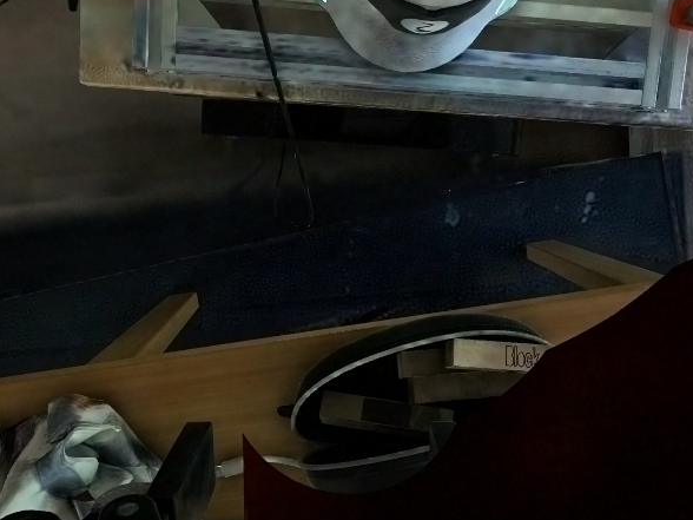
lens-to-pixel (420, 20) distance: 16.6 in
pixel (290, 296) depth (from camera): 36.2 in
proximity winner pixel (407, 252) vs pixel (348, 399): pixel (348, 399)
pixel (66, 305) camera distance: 35.9 in
